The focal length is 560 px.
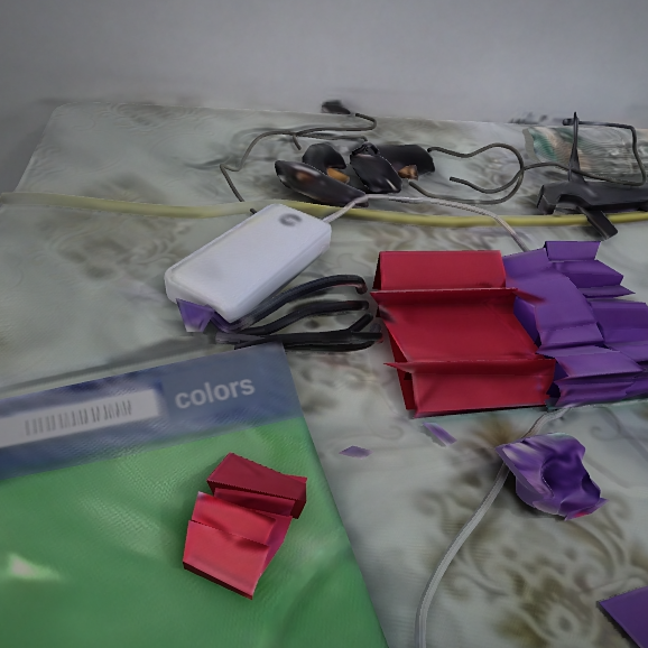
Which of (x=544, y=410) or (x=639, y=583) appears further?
(x=544, y=410)

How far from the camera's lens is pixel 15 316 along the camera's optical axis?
0.46 m

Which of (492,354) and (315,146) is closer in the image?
(492,354)

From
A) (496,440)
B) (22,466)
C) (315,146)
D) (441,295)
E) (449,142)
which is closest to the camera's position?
(22,466)

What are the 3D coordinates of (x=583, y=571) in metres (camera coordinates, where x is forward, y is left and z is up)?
(0.347, -0.158, -0.150)

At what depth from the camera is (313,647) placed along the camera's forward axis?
0.949 ft

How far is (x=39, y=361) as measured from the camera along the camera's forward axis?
1.395 ft

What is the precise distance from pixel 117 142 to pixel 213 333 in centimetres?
34.7

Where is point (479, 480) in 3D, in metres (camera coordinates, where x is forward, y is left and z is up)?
(0.385, -0.105, -0.106)

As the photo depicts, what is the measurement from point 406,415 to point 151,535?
0.19 metres

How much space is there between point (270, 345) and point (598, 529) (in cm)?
25.4

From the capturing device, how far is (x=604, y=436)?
0.42 metres

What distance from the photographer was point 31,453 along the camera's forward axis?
350mm

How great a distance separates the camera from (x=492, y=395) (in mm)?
420

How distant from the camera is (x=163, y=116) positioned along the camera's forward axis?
2.409 ft

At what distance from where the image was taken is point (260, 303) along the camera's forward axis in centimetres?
47.8

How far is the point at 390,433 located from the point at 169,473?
155 mm
